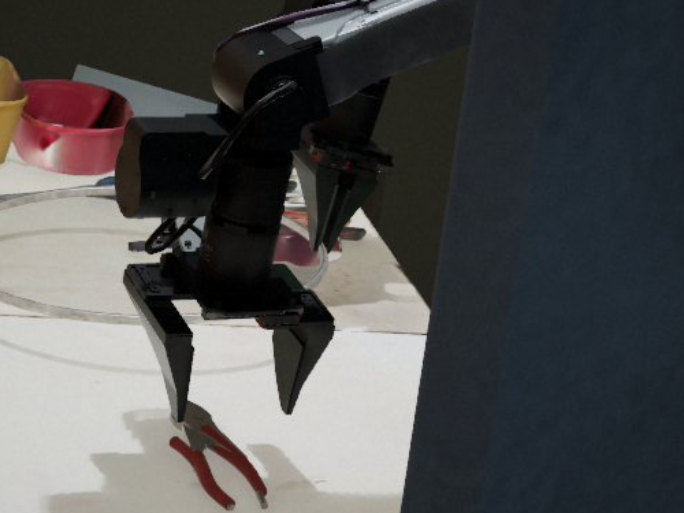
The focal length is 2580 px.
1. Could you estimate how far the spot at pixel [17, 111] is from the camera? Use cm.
about 263 centimetres
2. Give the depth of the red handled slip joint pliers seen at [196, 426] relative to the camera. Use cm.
about 206 centimetres
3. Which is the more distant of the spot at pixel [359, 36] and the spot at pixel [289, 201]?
the spot at pixel [289, 201]
